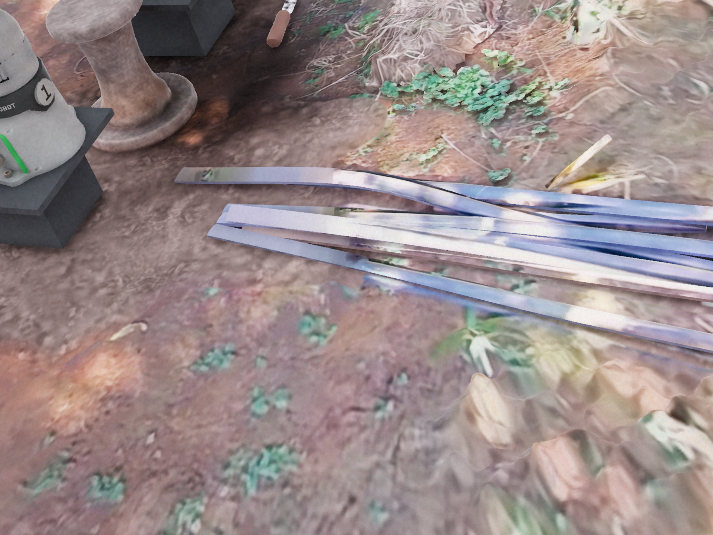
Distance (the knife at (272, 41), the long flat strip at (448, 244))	2.4 feet
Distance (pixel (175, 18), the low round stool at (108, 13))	0.8 feet
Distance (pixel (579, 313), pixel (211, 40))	3.5 feet
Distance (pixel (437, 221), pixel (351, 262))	0.4 feet
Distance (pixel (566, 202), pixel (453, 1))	1.9 feet
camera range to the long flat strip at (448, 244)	6.6 feet
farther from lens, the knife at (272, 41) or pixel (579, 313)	the knife at (272, 41)
